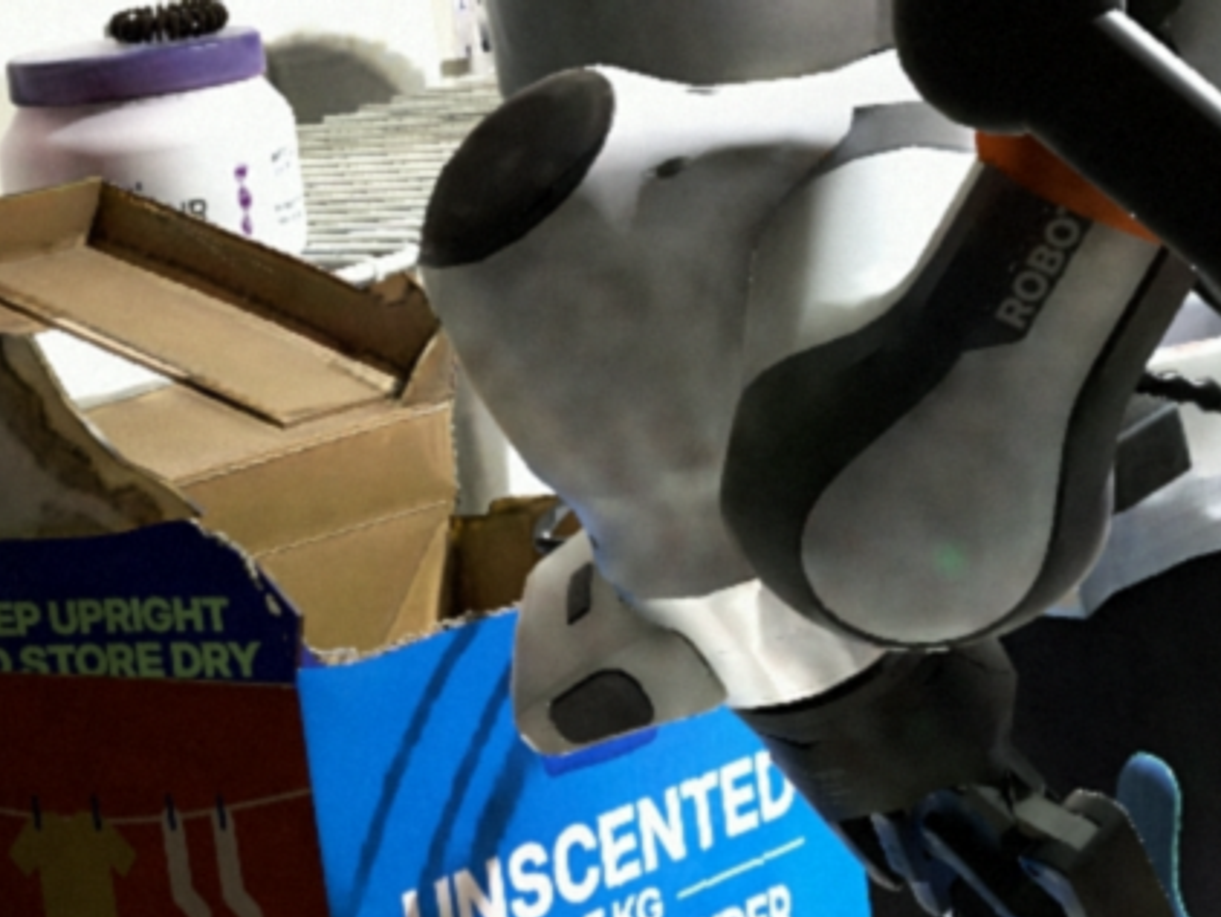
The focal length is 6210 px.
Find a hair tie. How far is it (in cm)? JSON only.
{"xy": [122, 24], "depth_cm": 221.3}
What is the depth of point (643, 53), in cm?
250.6
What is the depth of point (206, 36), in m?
2.224
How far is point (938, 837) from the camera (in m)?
1.790
